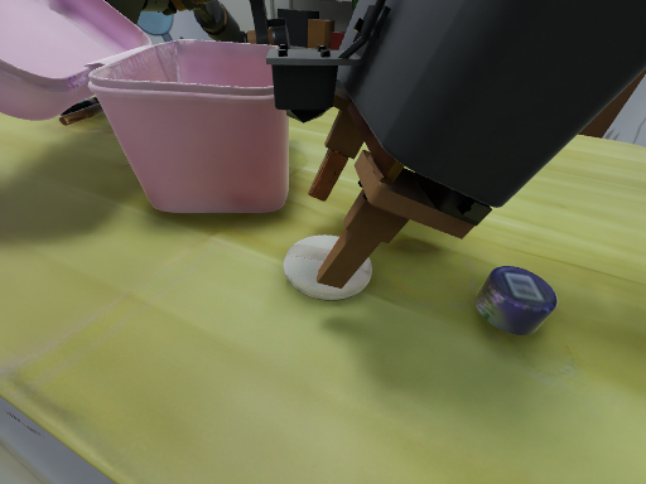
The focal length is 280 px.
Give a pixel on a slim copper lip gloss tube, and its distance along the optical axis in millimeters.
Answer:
(75,117), 358 millimeters

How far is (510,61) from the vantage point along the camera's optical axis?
0.058 m

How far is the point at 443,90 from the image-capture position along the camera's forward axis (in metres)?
0.063

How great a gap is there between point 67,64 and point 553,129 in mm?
308

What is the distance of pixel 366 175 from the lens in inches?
3.51

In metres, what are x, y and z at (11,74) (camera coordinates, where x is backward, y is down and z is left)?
(-0.143, -0.084, 0.156)

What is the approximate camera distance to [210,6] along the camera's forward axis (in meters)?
0.529

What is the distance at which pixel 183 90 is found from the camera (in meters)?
0.160

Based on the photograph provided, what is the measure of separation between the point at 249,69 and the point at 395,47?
0.923 ft

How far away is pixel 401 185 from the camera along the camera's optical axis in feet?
0.289

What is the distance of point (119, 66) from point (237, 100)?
0.337 feet

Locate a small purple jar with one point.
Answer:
(521, 308)

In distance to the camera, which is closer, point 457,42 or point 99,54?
point 457,42

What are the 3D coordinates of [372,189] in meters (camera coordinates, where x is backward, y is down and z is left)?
(-0.082, -0.015, -0.014)

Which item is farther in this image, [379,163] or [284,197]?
[284,197]

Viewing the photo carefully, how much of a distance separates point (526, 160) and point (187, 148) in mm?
182

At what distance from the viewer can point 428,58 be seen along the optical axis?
2.60 inches

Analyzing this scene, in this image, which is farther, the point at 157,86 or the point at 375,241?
the point at 157,86

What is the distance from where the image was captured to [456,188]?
0.077 m
